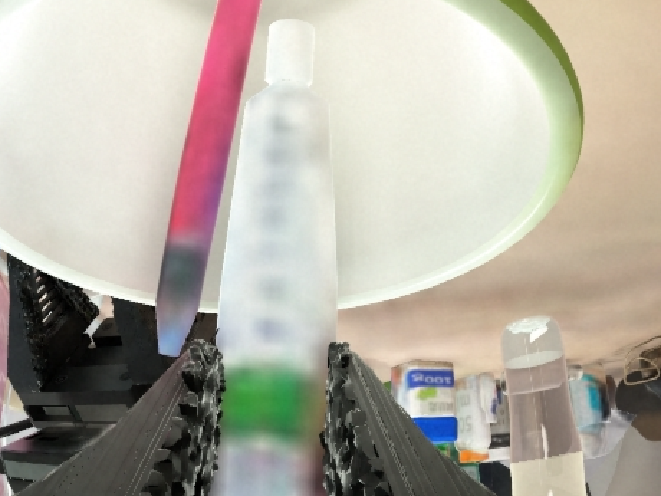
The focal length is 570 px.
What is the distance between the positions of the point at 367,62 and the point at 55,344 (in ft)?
0.69

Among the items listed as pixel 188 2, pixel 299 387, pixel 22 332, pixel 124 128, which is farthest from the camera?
pixel 22 332

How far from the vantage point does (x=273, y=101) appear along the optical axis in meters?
0.10

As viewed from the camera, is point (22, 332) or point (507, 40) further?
point (22, 332)

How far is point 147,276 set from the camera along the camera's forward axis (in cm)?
11.5

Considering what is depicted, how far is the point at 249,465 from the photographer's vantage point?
97 millimetres

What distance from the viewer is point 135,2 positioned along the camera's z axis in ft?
0.42

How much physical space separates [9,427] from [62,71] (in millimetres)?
263

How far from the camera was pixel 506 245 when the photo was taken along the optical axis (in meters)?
0.10

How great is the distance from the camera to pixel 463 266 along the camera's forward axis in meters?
0.11

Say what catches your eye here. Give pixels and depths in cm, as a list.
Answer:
- pink pen (199,204): 11.1 cm
- bottle (549,444): 42.2 cm

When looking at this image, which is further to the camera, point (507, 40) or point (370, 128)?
point (370, 128)

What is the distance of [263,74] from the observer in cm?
14.3

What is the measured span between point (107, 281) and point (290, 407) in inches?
1.80

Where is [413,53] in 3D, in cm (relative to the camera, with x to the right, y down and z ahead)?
(1.9, -4.3, 12.1)

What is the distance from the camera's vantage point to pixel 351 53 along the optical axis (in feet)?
0.45

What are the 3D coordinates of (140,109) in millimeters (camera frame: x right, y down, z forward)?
(-44, -31, 123)

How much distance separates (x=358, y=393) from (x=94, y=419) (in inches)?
8.32
